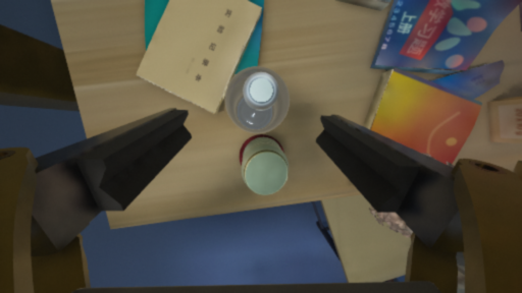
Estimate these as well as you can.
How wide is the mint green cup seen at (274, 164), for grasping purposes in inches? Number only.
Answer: 2.5
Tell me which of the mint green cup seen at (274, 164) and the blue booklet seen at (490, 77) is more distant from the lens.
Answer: blue booklet
